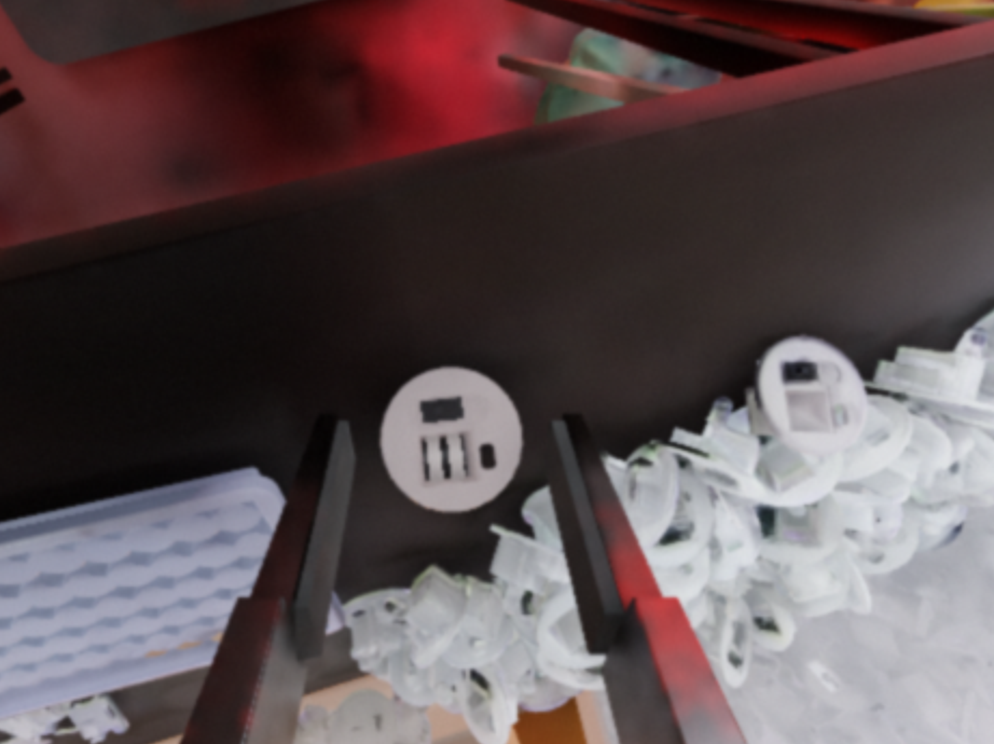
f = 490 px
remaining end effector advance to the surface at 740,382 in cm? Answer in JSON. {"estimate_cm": 3.8}
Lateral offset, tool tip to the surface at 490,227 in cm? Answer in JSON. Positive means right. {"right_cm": 0.8}
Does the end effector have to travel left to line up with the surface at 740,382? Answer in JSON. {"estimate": false}
